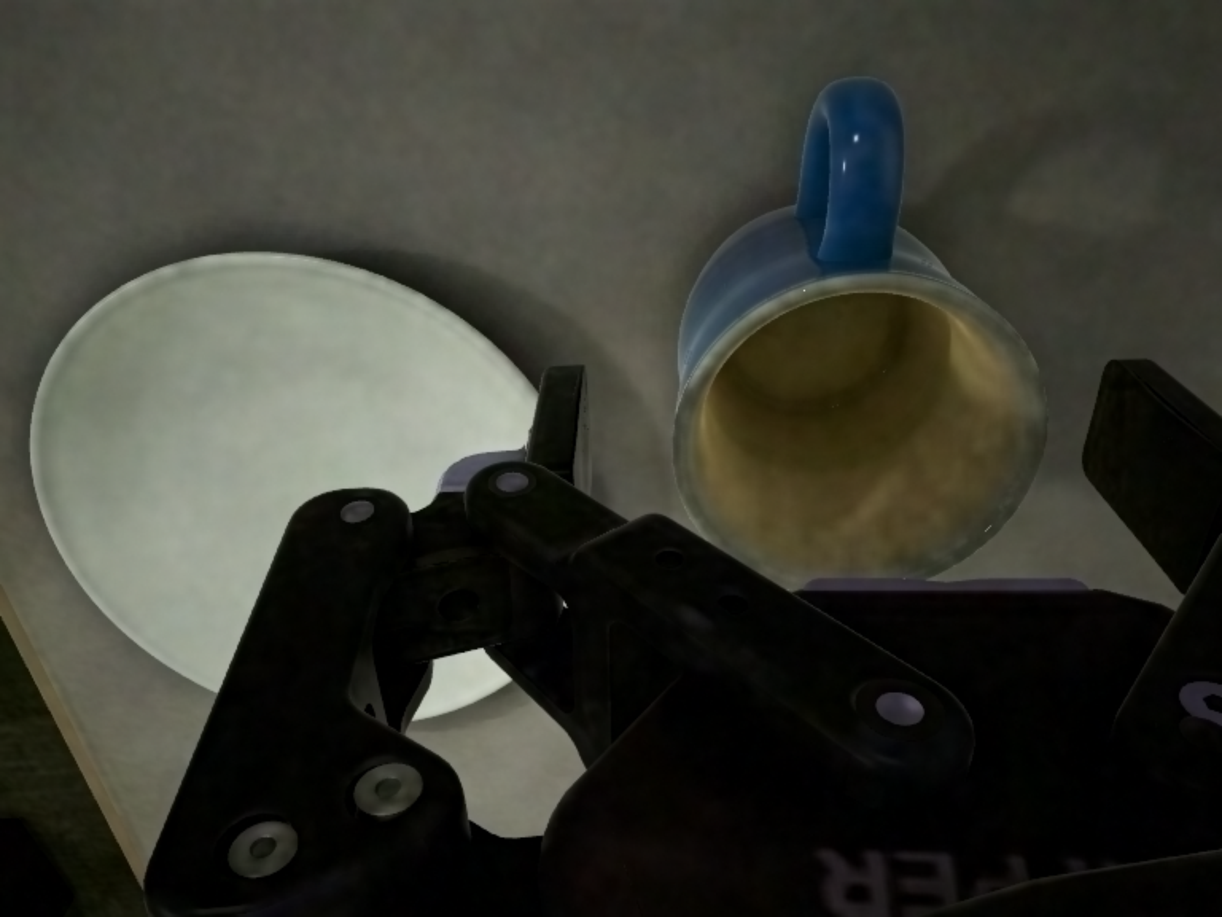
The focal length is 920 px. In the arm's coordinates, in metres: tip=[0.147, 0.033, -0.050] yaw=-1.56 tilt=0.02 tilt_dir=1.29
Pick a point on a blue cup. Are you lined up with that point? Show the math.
Blue cup: at (872, 470)
Where the gripper would land: (797, 306)
Gap right in the picture ≈ 0.015 m
Gap up in the picture ≈ -0.027 m
Picture right, in the arm's axes = (cos(yaw), sin(yaw)) = (cos(-1.56), sin(-1.56)) = (0.011, -1.000)
Picture up, in the arm's axes = (-sin(yaw), cos(yaw)) = (1.000, 0.011)
Move = gap right × picture right + gap up × picture up = 0.015 × (0.011, -1.000) + (-0.027) × (1.000, 0.011) = (-0.027, -0.015) m
Goal = tip + move = (0.147, 0.033) + (-0.027, -0.015) = (0.120, 0.018) m
Distance to move = √((-0.027)² + (-0.015)²) = 0.031 m
Lined up (within 0.02 m)? 0.031 ≥ 0.02, so no
